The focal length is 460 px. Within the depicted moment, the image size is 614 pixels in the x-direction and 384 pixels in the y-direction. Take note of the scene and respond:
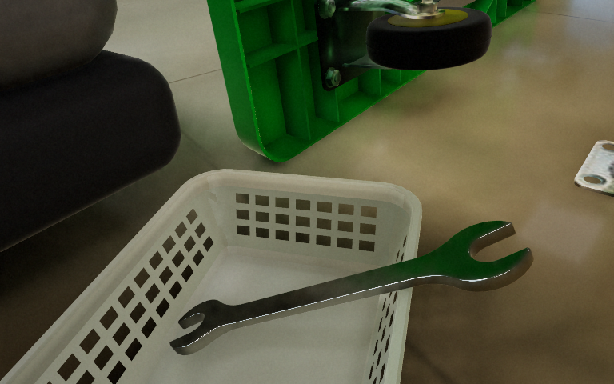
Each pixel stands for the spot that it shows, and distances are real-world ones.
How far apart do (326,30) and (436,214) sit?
0.173 metres

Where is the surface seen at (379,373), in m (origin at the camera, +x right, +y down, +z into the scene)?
(0.026, 0.066, 0.166)

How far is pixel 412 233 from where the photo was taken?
0.201 metres

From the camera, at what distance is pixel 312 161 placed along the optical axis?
369 mm

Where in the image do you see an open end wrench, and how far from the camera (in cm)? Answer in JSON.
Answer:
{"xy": [460, 272], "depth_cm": 15.7}

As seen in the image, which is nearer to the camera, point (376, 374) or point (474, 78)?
point (376, 374)

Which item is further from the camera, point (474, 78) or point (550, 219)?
point (474, 78)

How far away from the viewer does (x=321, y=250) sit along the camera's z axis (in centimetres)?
25.7

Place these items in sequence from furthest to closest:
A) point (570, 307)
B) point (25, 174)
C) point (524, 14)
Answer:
point (524, 14)
point (570, 307)
point (25, 174)

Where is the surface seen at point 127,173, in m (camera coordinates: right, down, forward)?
(-0.097, -0.010, 0.248)

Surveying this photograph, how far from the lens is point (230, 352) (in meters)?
0.217

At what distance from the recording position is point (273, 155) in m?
0.364

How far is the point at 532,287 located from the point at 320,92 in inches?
9.62

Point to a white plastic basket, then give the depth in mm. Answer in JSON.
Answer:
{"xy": [236, 355], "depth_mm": 215}

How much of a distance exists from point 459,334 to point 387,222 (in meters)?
0.065

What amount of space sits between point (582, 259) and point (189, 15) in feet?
2.719

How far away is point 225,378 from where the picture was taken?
206mm

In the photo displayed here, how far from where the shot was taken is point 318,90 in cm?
41.1

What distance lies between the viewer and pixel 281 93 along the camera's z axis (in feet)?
1.254
